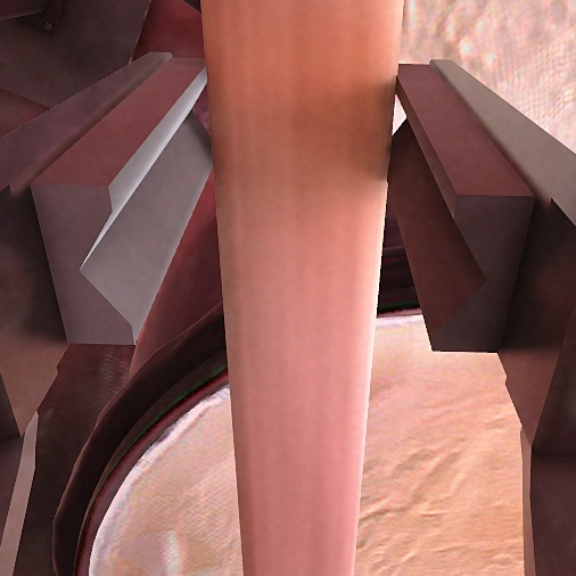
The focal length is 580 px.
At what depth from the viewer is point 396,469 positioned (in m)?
0.289

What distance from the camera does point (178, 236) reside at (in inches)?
3.35

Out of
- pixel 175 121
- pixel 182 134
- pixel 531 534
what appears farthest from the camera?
pixel 182 134

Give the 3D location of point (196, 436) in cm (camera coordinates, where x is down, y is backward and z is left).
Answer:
(6.9, -27.5, 4.2)

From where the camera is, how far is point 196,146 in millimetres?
105

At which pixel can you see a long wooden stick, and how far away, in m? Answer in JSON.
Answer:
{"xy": [304, 437], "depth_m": 0.141}

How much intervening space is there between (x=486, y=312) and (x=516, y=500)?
11.30 inches

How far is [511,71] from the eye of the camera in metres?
0.204

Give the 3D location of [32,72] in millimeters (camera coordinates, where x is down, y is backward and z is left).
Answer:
(-337, -902, 398)

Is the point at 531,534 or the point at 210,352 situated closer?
the point at 531,534

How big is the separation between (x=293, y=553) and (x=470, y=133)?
0.134 m

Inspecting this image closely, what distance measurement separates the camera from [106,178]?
57 millimetres

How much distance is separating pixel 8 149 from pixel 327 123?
55mm

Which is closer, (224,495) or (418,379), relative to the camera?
(418,379)

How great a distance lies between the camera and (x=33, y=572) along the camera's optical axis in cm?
50.3

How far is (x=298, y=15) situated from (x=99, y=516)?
28.1 cm

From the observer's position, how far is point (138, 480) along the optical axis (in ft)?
0.935

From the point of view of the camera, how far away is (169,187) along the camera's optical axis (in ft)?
0.288
